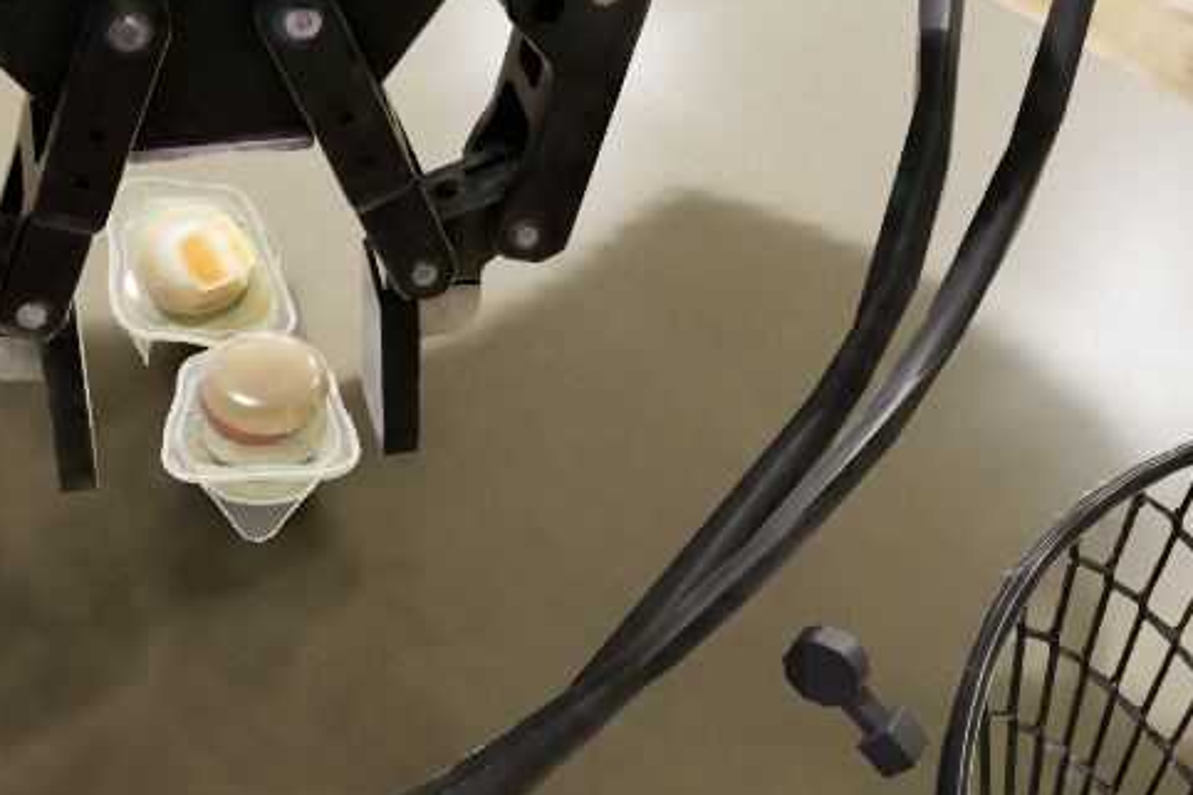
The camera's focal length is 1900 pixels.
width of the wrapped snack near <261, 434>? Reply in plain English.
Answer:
35 millimetres
